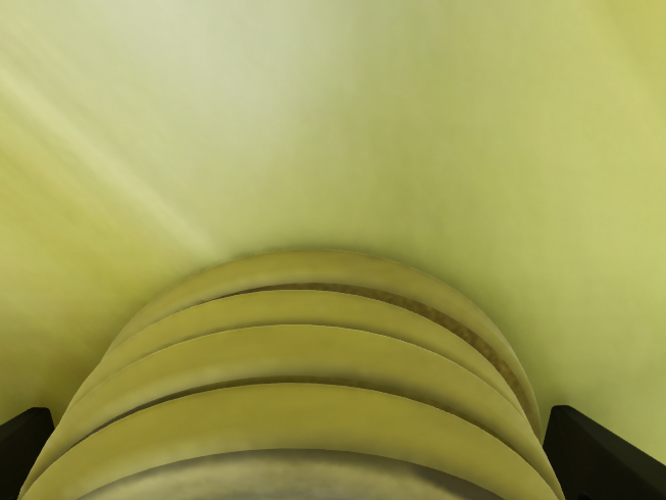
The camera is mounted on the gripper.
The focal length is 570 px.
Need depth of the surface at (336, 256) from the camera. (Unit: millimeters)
Estimated at 86mm.

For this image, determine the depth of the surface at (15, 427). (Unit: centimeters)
Looks like 9.2cm.

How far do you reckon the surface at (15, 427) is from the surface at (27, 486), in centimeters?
Estimated: 2.4cm.

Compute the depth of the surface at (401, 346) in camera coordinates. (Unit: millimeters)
Approximately 72mm.

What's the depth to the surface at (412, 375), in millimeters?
About 67mm.

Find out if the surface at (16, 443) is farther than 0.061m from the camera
yes

